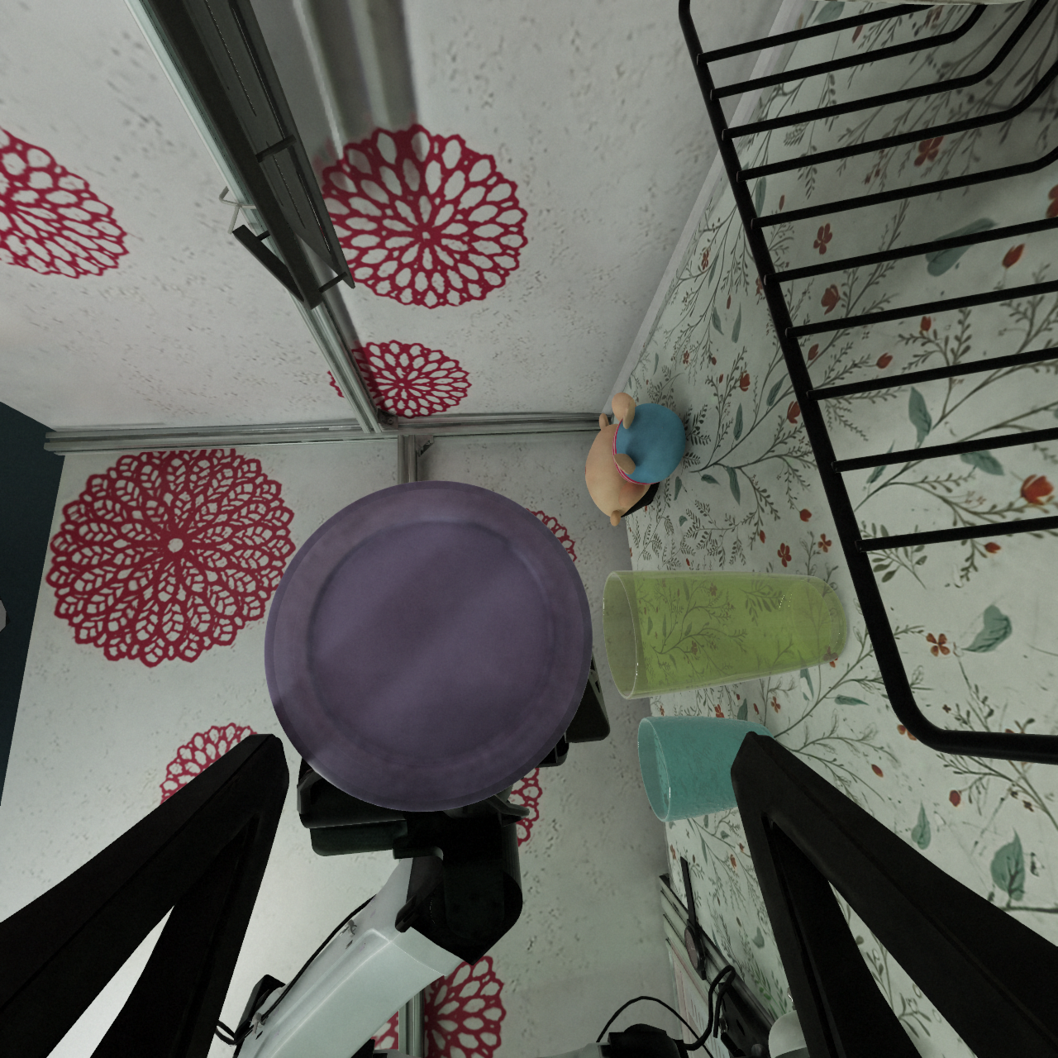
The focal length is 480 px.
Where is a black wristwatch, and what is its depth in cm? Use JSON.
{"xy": [695, 952], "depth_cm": 56.0}
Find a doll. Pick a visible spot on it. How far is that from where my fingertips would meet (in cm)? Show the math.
Where the fingertips would meet: at (516, 763), depth ≈ 9.5 cm
Doll: at (617, 486), depth ≈ 58.0 cm
Forward = object depth − fingertip depth = 58.0 − 9.5 = 48.5 cm
Right of the fingertips ≈ 11.0 cm
Down from the fingertips ≈ -9.8 cm
Straight-line distance = √(forward² + right² + down²) = √(48.5² + 11.0² + (-9.8)²) = 50.7 cm
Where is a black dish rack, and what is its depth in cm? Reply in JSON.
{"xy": [859, 556], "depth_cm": 13.6}
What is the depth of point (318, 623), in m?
0.09
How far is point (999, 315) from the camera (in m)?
0.21
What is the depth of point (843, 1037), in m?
0.07
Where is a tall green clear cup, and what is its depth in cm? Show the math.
Location: (778, 628)
Edge pixels: (724, 570), (724, 685)
Size in the image = 685 − 570 = 115 px
True size ≈ 7.3 cm
Depth = focal length × true size ÷ size in the image = 480 × 7.3 ÷ 115 = 30.5 cm
